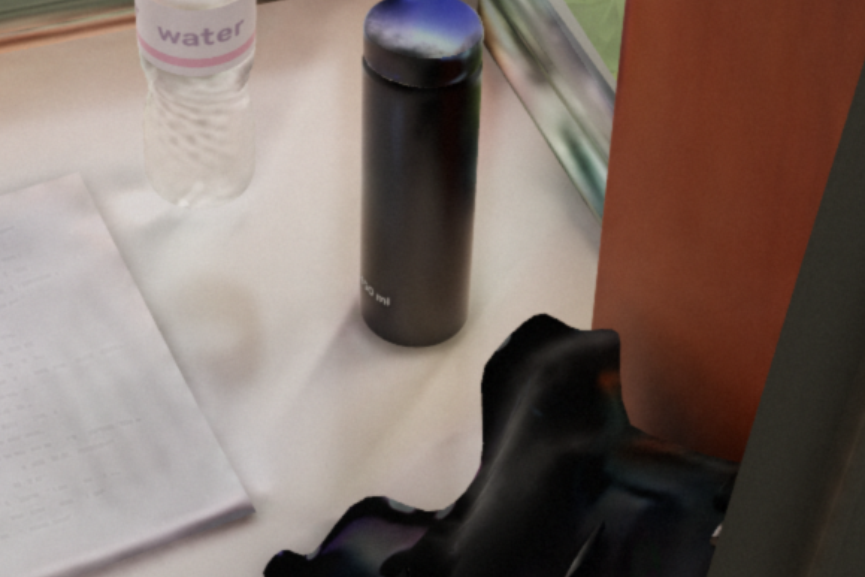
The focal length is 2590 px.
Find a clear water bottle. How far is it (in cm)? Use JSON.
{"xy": [206, 132], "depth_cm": 149.4}
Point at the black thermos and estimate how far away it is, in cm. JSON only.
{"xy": [416, 242], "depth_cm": 140.9}
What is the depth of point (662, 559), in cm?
114.1
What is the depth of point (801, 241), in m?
1.09
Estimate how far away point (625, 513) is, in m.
1.16
